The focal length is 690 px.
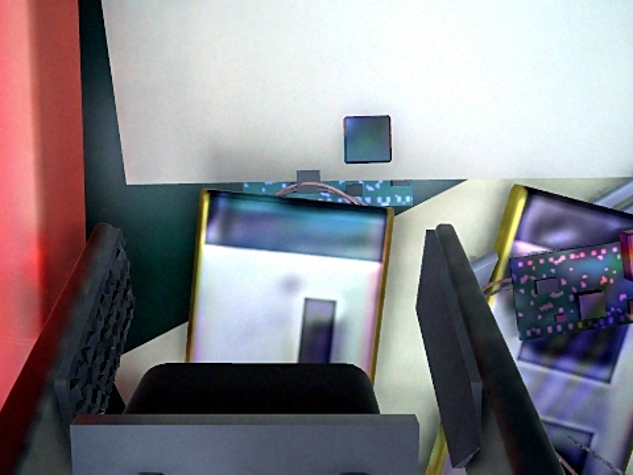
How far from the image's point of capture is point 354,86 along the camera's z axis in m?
0.21

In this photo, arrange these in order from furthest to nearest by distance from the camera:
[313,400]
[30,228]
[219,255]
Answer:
[219,255]
[30,228]
[313,400]

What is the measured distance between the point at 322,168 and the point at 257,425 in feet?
0.53

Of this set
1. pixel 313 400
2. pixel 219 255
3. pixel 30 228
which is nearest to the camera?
pixel 313 400

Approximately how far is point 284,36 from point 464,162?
6.6 centimetres

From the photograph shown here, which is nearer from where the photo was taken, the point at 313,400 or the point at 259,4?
the point at 313,400

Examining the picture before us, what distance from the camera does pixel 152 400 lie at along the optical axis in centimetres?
6.1

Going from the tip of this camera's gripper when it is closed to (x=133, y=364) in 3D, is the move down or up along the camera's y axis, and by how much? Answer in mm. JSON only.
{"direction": "down", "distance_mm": 32}

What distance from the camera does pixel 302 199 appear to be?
202 mm

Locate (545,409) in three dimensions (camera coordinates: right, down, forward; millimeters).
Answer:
(68, 52, 210)

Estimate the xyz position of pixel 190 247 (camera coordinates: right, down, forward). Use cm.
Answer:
(-3.9, 0.3, 21.3)

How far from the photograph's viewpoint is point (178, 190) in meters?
0.21

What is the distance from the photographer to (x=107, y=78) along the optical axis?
206mm

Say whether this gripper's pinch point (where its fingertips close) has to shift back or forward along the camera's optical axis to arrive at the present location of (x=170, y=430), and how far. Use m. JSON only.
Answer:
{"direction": "back", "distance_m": 0.115}

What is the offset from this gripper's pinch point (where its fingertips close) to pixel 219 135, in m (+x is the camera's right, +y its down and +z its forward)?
(-0.019, -0.038, 0.039)

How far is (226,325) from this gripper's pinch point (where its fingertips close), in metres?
0.04

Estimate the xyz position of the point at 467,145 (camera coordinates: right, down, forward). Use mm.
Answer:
(45, -28, 209)

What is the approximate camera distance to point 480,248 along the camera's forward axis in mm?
214

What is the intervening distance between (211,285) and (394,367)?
0.208ft

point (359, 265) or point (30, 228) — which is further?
point (359, 265)

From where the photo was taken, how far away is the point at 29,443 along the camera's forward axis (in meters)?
0.11

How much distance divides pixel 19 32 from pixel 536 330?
156mm

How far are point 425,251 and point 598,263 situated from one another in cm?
6.5

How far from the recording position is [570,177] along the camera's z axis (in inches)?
8.29

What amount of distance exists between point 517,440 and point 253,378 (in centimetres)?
6.2

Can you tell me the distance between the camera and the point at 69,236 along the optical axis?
0.570 ft
